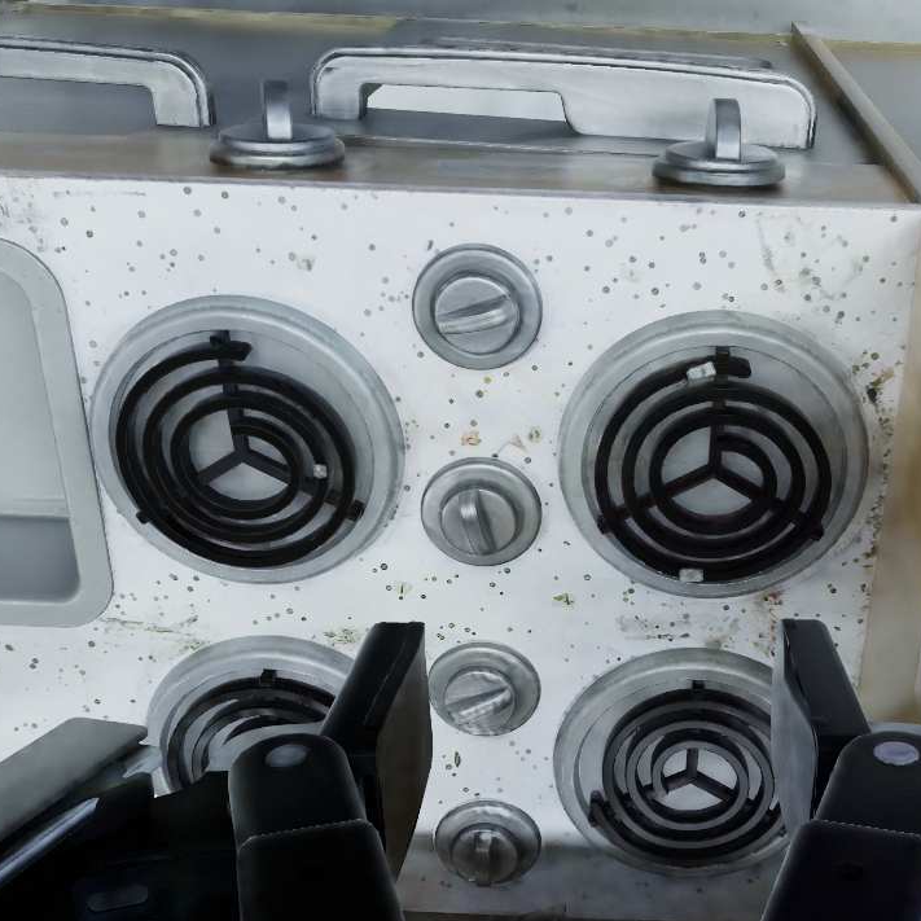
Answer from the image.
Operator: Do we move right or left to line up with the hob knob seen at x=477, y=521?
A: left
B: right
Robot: A
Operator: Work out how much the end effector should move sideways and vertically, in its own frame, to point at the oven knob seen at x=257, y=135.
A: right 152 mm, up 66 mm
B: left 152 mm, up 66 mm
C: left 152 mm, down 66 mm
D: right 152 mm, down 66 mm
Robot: B
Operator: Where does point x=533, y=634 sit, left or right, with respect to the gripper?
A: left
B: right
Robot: A
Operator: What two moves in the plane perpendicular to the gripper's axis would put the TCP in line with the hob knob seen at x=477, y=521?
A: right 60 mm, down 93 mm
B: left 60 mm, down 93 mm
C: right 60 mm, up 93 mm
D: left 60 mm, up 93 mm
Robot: B
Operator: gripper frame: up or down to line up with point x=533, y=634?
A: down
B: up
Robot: A
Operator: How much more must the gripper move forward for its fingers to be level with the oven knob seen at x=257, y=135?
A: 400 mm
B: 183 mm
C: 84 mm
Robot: A
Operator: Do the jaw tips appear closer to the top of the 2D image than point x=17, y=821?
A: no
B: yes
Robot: B
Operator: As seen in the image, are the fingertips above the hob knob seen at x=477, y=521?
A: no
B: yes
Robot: A
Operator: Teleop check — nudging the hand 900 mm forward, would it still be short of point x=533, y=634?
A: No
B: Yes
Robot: A
